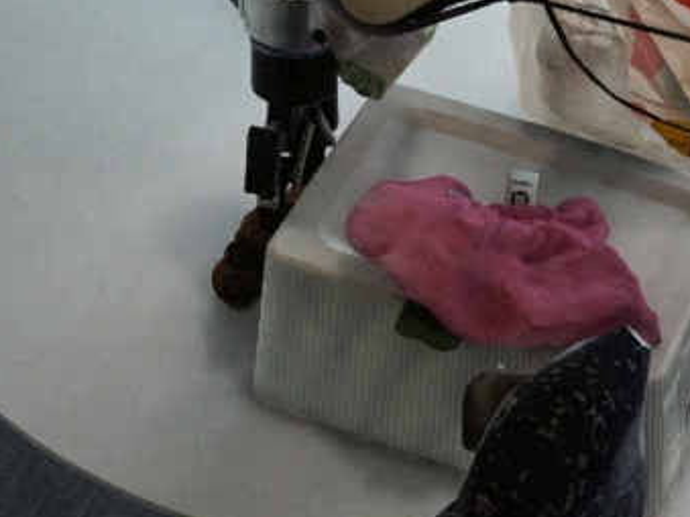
**Question:** Estimate the real-world distance between the surface at [621, 377] and the pink cloth at [560, 285]. Round it.
**Answer:** 0.4 meters

**Question:** Please report the distance between the lens and the pink cloth at [560, 285]. Round it.
**Answer:** 2.2 meters

**Question:** How far away does the surface at [599, 355] sit from the point where this was shot? Round it.
**Answer:** 1.8 meters

**Question:** Q: distance between the surface at [599, 355] and the surface at [218, 438]? Round it.
**Answer:** 0.6 meters

**Question:** How far back from the lens is the surface at [64, 383]? Round it.
**Answer:** 2.4 meters

**Question:** Which one is less deep in the scene, the surface at [652, 324] or the surface at [621, 377]?
**Answer:** the surface at [621, 377]

**Question:** Is the surface at [218, 438] less than 1 meter away from where the picture was taken? Answer yes or no.
**Answer:** no

